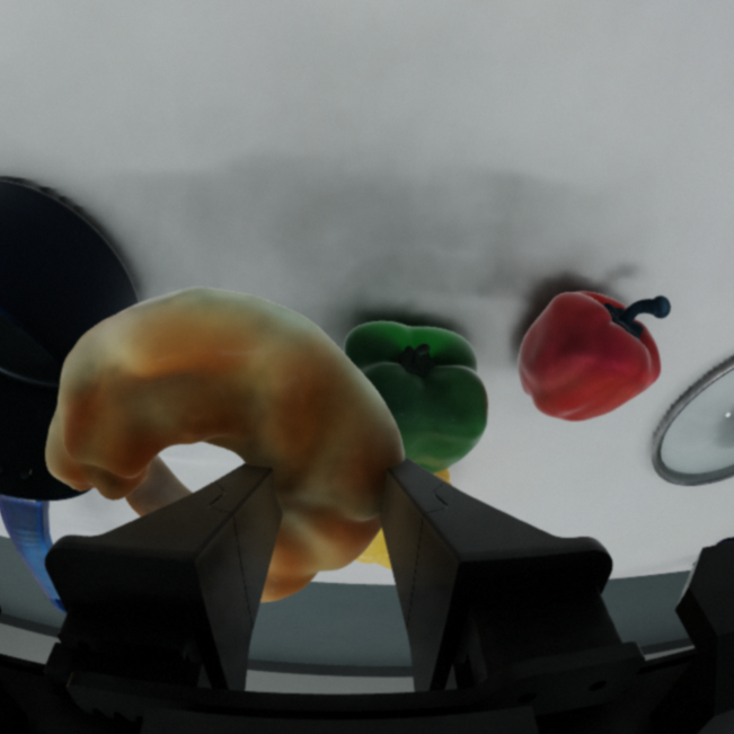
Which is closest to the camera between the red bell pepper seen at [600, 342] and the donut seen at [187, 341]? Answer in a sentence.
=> The donut is closest.
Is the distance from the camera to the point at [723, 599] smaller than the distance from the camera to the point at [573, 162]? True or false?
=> True.
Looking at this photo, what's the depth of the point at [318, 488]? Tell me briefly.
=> Looks like 12.7 cm.
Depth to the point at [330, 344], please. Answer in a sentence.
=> The point at [330, 344] sits about 12.3 cm away.
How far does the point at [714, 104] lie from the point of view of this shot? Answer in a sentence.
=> It's roughly 19.0 cm from the lens.
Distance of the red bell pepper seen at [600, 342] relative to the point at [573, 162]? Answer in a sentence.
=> It's about 8.2 cm.
